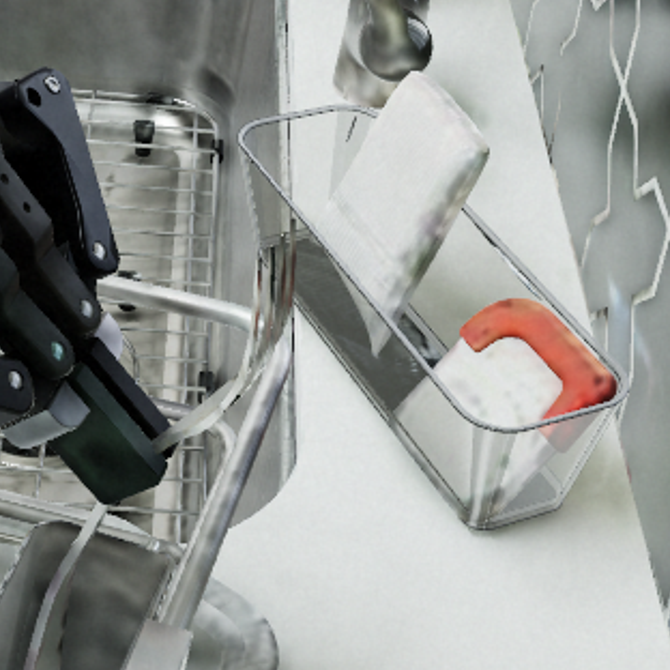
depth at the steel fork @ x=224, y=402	0.41m
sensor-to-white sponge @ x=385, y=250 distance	0.75m
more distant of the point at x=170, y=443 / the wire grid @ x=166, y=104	The wire grid @ x=166, y=104
